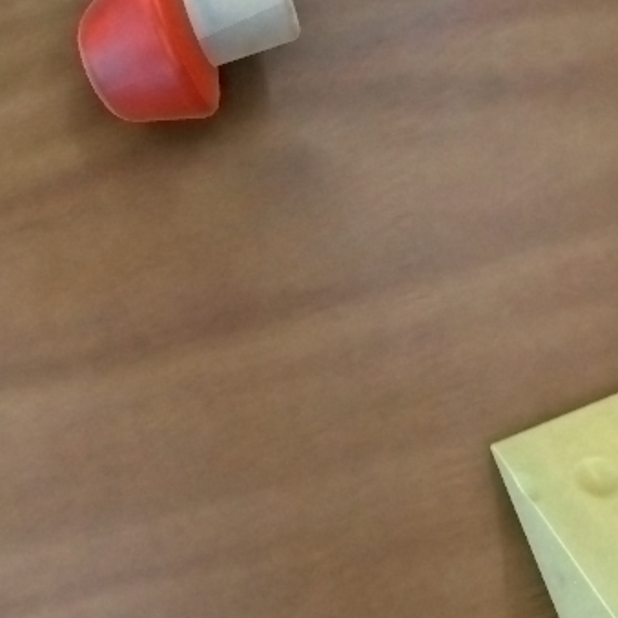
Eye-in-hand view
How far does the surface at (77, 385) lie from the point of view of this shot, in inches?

roughly 4 inches

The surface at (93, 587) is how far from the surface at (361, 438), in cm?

roughly 6 centimetres

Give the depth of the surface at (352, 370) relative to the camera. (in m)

roughly 0.12 metres

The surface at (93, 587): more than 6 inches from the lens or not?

no

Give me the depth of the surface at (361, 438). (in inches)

roughly 5 inches

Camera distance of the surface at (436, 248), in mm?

roughly 127 millimetres

